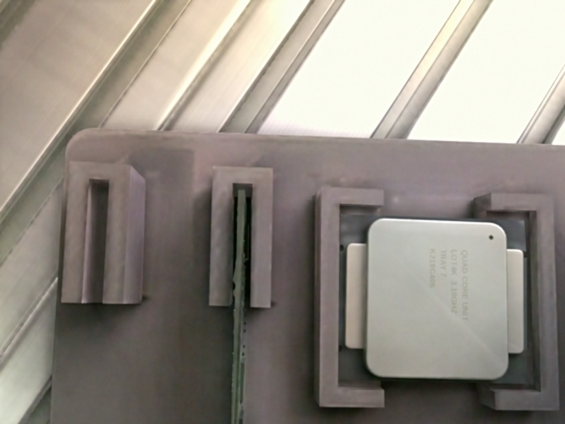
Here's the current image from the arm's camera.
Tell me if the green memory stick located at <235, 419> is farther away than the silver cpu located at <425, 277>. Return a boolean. false
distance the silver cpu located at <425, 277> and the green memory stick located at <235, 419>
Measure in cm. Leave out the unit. 6.2
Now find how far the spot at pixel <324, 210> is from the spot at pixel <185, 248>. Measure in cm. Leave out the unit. 4.2
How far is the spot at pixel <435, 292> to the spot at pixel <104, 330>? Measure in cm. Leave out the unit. 9.2
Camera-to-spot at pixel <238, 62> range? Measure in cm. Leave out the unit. 18.4
